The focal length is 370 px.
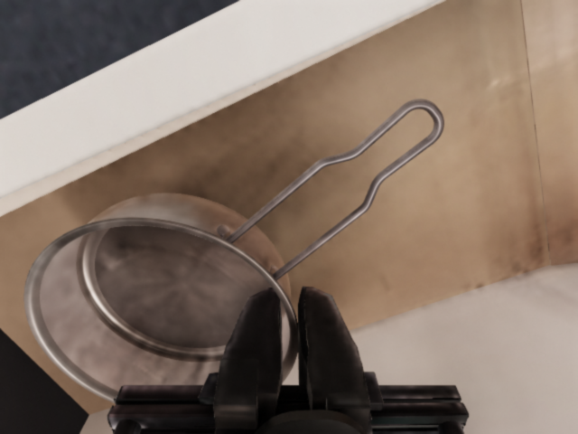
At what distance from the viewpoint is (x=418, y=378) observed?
171 millimetres

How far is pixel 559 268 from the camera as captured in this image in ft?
0.62

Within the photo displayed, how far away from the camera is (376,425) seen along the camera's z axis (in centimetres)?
10.6

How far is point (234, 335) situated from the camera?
116 millimetres

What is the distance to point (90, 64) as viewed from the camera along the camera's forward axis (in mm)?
562

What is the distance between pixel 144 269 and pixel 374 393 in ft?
0.34

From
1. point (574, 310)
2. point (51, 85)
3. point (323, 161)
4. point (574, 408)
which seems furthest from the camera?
point (51, 85)

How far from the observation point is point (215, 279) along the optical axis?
15.5cm

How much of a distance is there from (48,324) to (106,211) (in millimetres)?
50

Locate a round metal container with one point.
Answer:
(204, 257)

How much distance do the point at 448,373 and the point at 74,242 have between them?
0.17 meters

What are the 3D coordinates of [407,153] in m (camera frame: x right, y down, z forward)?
(0.031, -0.017, 0.097)

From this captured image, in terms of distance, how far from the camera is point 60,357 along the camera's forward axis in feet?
0.47

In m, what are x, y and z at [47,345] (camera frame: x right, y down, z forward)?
(-0.091, 0.048, 0.138)

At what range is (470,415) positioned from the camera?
148 mm

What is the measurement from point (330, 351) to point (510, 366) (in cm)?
9.9

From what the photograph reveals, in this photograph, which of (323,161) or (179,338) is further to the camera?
(179,338)

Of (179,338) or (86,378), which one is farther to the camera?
(179,338)
